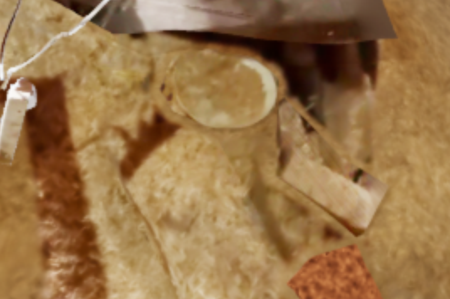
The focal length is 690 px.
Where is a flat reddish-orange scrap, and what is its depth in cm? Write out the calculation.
Location: (346, 294)
Endpoints: (299, 297), (369, 271)
Size in pixels = √((369 - 299)² + (297 - 271)²) = 75 px
Physical size ≈ 15.4 cm
Depth = focal length × physical size / size in pixels = 690 × 15.4 / 75 = 141.7 cm
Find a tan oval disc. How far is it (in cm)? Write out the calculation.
Location: (197, 79)
Endpoints: (164, 77), (275, 101)
Size in pixels = √((275 - 164)² + (101 - 77)²) = 114 px
Physical size ≈ 24.8 cm
Depth = focal length × physical size / size in pixels = 690 × 24.8 / 114 = 150.1 cm
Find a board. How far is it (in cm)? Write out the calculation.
Location: (303, 167)
Endpoints: (275, 132), (372, 215)
Size in pixels = √((372 - 275)² + (215 - 132)²) = 128 px
Physical size ≈ 27.0 cm
Depth = focal length × physical size / size in pixels = 690 × 27.0 / 128 = 145.5 cm
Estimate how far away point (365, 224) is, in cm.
138.4
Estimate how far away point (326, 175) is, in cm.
143.0
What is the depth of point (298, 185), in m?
1.409
